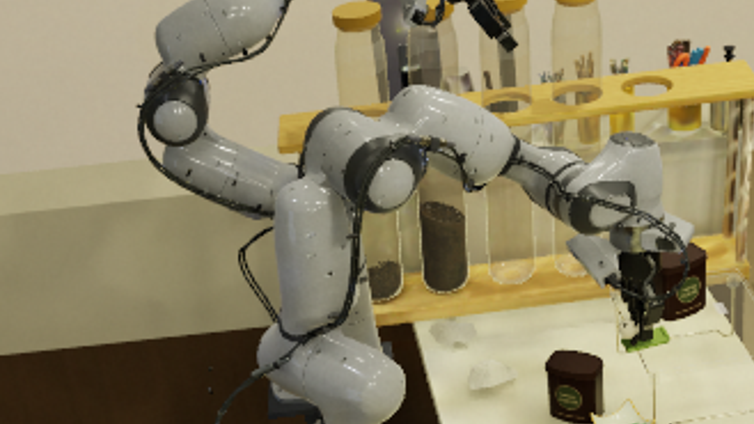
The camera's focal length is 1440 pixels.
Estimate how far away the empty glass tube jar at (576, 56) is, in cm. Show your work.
True span ≈ 19.0 cm
Opposite edges: (576, 2), (576, 105)
Span in the image = 105 − 2 = 103 px
Depth = focal length × true span ÷ span in the image = 1440 × 19.0 ÷ 103 = 265.6 cm
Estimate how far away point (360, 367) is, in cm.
204.3
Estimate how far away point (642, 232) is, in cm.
223.3
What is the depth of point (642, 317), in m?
2.342
